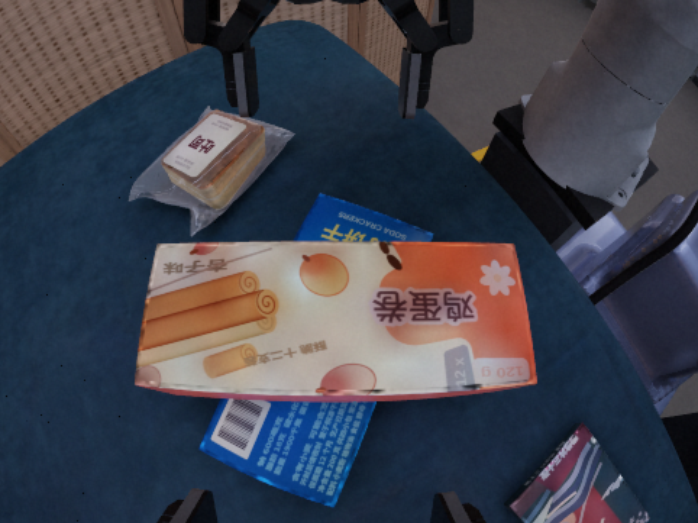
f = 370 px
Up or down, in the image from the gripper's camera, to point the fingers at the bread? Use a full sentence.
For pointing at the bread, the required shift in the wrist image is up.

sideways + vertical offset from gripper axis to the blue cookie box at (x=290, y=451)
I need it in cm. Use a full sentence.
The sideways and vertical offset from the gripper's axis to the blue cookie box at (x=290, y=451) is 2.5 centimetres to the left and 2.8 centimetres down.

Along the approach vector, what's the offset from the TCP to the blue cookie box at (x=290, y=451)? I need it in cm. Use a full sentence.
Only counting the approach direction, the blue cookie box at (x=290, y=451) is forward of the fingertip plane by 9.9 centimetres.

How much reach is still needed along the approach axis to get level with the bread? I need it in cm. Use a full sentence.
Counting only the direction the gripper points, the bread is ahead of the jaw tips by 19.1 centimetres.

